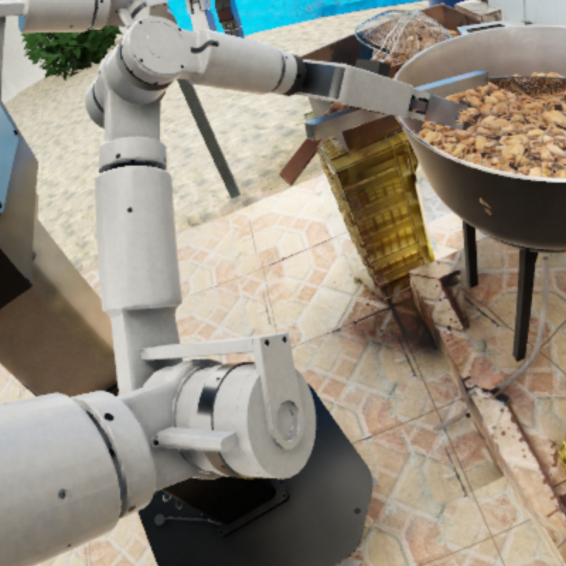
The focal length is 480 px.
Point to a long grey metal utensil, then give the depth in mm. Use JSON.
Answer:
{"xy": [521, 89], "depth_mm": 744}

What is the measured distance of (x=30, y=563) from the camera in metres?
0.203

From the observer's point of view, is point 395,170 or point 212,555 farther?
point 395,170

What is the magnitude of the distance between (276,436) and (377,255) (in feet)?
3.525

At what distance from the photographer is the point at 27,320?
1.582 feet

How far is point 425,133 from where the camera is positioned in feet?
2.909

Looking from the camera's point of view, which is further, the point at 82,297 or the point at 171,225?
the point at 82,297

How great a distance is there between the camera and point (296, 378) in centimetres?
34.7

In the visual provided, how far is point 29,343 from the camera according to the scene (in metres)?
0.498

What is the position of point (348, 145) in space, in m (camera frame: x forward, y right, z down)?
(1.111, 0.154, -0.331)

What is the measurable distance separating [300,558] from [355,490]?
0.593 feet

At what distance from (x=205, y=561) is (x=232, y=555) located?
64mm

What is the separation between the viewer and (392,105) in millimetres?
498

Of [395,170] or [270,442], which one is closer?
[270,442]

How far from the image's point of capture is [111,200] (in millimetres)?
388

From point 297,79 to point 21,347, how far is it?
426 millimetres

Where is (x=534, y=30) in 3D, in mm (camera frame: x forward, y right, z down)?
(876, 555, -579)

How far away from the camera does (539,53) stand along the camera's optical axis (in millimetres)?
901
